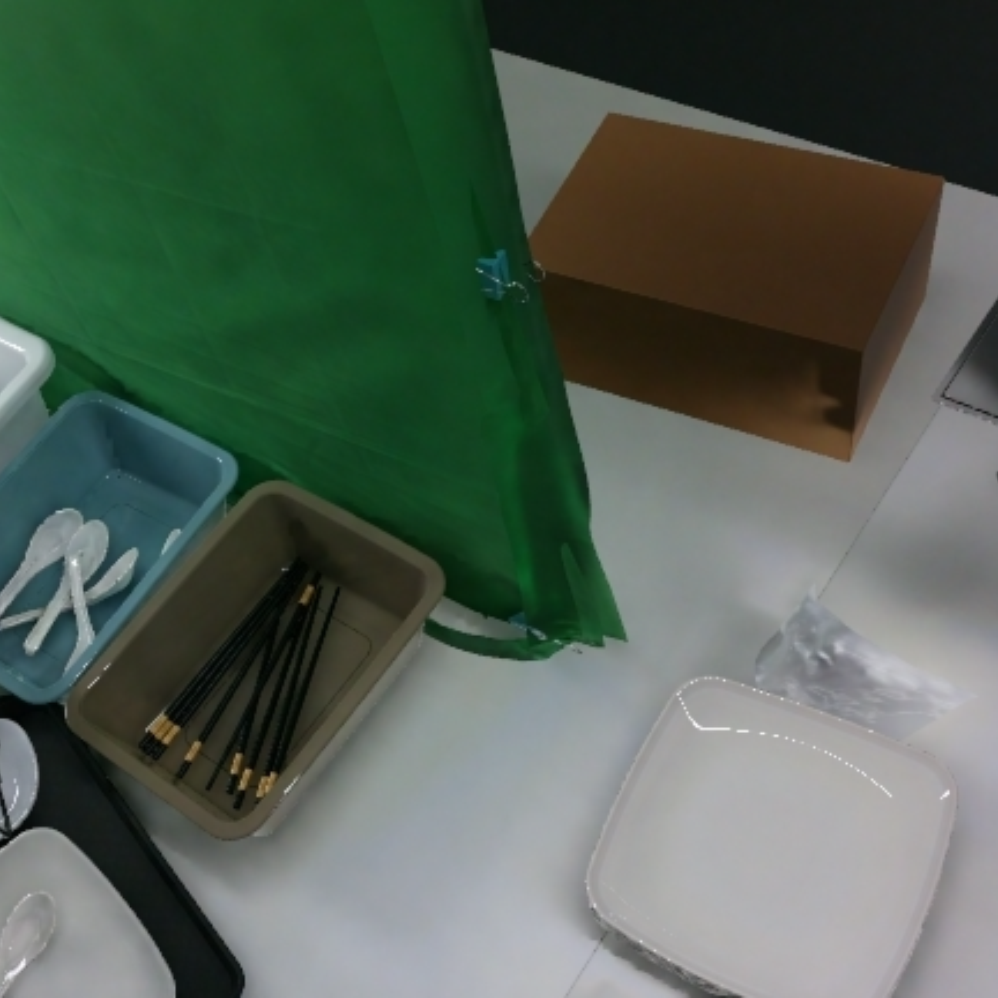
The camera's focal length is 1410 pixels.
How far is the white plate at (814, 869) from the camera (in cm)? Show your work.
True span ≈ 23.8 cm
Opposite edges: (718, 987), (828, 714)
Span in pixels = √((828 - 718)² + (987 - 714)²) = 294 px
Depth = focal length × true span / span in pixels = 1410 × 23.8 / 294 = 114.1 cm
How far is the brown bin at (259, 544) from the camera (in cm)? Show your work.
True span ≈ 30.7 cm
Opposite edges: (149, 790), (364, 520)
Span in pixels = √((364 - 149)² + (790 - 520)²) = 345 px
Depth = focal length × true span / span in pixels = 1410 × 30.7 / 345 = 125.5 cm
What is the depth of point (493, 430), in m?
1.033
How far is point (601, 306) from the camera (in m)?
1.321
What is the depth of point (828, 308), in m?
1.225
